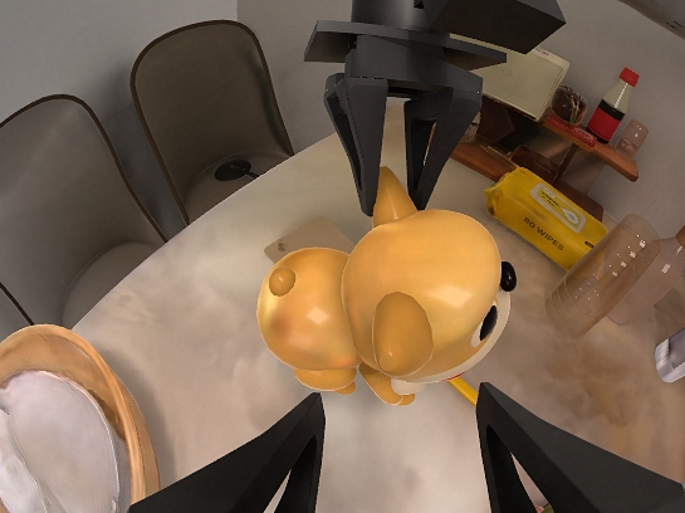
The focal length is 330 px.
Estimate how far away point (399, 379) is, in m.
0.190
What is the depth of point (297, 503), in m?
0.083
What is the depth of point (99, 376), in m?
0.230
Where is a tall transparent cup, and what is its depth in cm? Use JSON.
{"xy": [583, 283], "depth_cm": 34.9}
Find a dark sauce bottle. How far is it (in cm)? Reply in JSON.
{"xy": [606, 110], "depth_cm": 43.7}
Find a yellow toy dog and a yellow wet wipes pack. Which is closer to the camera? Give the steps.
Yellow toy dog: at (421, 311), depth ≈ 14.6 cm
Yellow wet wipes pack: at (557, 226), depth ≈ 43.8 cm
Comparison: 14.6 < 43.8
Closer: yellow toy dog
